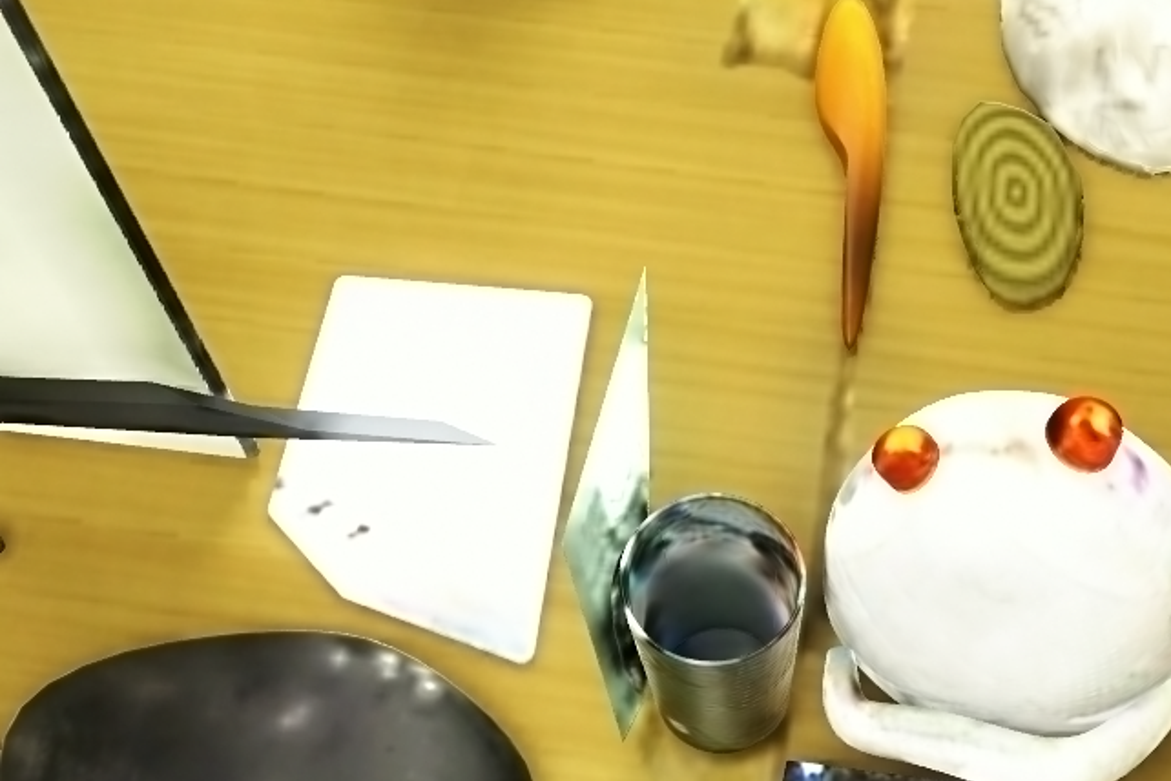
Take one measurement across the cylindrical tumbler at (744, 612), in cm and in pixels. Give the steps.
Actual size ≈ 8.1 cm
Edge pixels: (636, 649), (804, 593)
Size in pixels = √((804 − 636)² + (649 − 593)²) = 177 px
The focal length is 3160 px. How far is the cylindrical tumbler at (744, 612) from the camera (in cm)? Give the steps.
Distance = focal length × actual size / size in pixels = 3160 × 8.1 / 177 = 144.6 cm
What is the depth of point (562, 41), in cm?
173.4
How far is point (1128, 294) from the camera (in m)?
1.633
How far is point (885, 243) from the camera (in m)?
1.657
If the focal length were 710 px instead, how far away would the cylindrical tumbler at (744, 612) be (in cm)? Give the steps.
Distance = focal length × actual size / size in pixels = 710 × 8.1 / 177 = 32.5 cm
